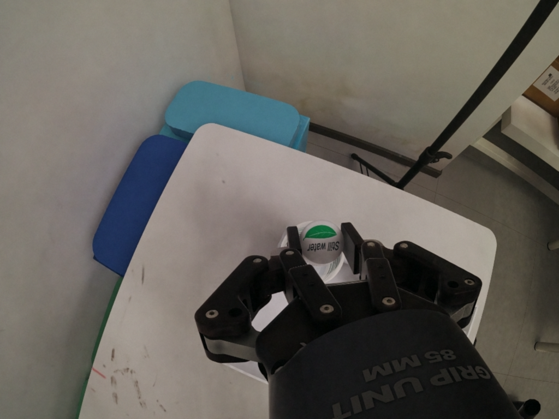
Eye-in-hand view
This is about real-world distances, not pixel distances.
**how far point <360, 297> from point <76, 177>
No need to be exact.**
~19 inches

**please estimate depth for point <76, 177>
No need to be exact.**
~16 inches

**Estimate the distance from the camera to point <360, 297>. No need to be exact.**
~5 inches

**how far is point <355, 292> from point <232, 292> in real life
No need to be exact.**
~2 inches

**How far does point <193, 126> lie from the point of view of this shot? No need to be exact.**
~22 inches

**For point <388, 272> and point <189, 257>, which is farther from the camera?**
point <189, 257>

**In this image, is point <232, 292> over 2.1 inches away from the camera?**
yes

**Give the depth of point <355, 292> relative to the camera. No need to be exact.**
~5 inches

